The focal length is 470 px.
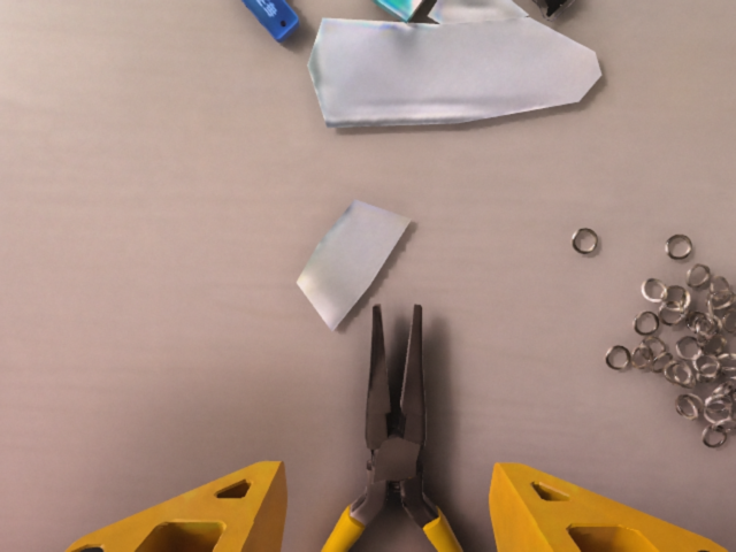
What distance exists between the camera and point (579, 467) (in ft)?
0.477

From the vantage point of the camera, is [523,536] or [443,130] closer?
[523,536]

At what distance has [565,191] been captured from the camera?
0.446 ft

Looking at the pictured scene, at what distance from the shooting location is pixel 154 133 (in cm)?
13.6

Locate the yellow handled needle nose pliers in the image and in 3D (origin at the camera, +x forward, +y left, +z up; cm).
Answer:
[403, 442], at (13.6, -1.0, -4.8)

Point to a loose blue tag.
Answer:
(278,9)

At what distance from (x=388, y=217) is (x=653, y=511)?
0.405 feet

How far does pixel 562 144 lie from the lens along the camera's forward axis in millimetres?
134

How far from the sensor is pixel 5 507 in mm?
150

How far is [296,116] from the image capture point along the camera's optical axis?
0.442 feet

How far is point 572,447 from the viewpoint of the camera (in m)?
0.145

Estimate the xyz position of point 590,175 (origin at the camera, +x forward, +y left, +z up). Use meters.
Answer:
(0.135, -0.064, 0.029)

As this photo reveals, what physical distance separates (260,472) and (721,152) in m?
0.148

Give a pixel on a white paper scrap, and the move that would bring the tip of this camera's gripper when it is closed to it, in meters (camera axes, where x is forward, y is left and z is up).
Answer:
(332, 294), offset (0.040, 0.014, 0.037)

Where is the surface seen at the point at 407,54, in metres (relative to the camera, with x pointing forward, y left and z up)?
(0.130, -0.011, 0.061)

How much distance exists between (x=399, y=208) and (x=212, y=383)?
3.07 inches

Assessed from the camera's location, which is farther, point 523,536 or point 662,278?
point 662,278

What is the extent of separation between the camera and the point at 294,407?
145 millimetres
